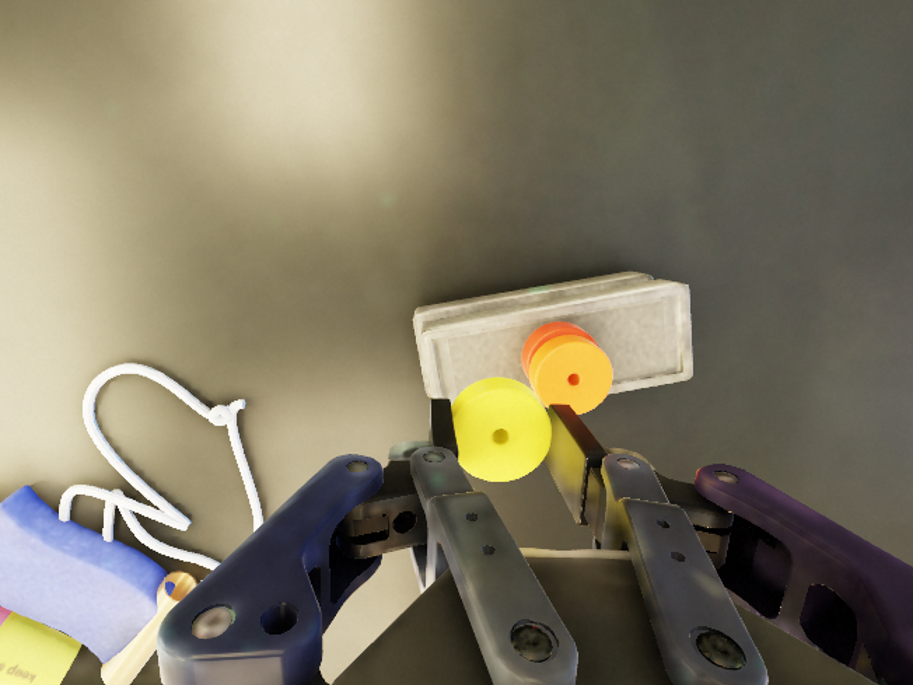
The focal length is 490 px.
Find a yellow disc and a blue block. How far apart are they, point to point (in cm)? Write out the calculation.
Yellow disc: pixel (504, 415), depth ≈ 15.9 cm
Blue block: pixel (49, 565), depth ≈ 29.4 cm
Difference across the image ≈ 27.5 cm
Depth difference = 29.4 − 15.9 = 13.5 cm
Distance = √(difference across the image² + depth difference²) = √(27.5² + 13.5²) = 30.6 cm
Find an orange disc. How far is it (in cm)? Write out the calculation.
Pixel: (581, 364)
Edges: (541, 346), (599, 404)
Span in the image = √((599 − 541)² + (404 − 346)²) = 82 px
Physical span ≈ 3.5 cm
Depth = focal length × physical span ÷ span in the image = 490 × 3.5 ÷ 82 = 20.9 cm
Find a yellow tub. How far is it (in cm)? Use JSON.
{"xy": [35, 653], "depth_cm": 30.5}
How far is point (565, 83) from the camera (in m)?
0.255
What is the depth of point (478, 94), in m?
0.255
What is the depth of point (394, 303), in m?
0.282
